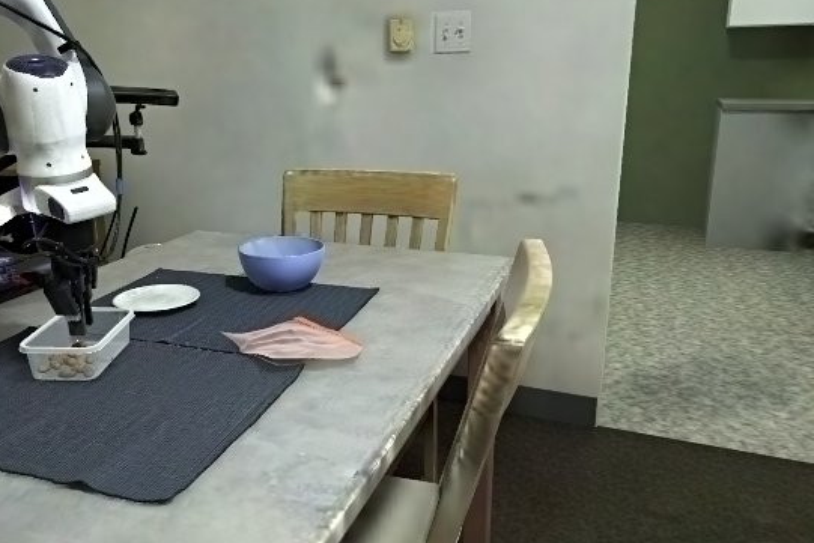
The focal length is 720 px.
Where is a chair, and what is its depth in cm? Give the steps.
Pixel: (370, 184)
Edge pixels: (283, 201), (454, 212)
Size in the image = sqrt((454 - 283)^2 + (212 - 201)^2) = 171 px
Physical size: about 41.3 cm
Distance from the camera = focal length * physical size / size in the image = 720 * 41.3 / 171 = 173.9 cm
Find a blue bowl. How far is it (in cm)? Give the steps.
Pixel: (267, 268)
Edge pixels: (241, 263), (321, 263)
Size in the image = 321 - 241 = 80 px
Physical size: about 13.6 cm
Distance from the camera = focal length * physical size / size in the image = 720 * 13.6 / 80 = 122.4 cm
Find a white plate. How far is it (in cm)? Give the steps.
Pixel: (179, 294)
Edge pixels: (113, 303), (200, 292)
Size in the image = sqrt((200 - 113)^2 + (303 - 292)^2) = 88 px
Physical size: about 13.9 cm
Distance from the camera = focal length * physical size / size in the image = 720 * 13.9 / 88 = 113.7 cm
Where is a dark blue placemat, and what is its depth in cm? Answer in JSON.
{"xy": [202, 396], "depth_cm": 84.5}
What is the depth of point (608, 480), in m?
2.003
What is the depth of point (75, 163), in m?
0.865
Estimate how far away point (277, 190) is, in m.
2.572
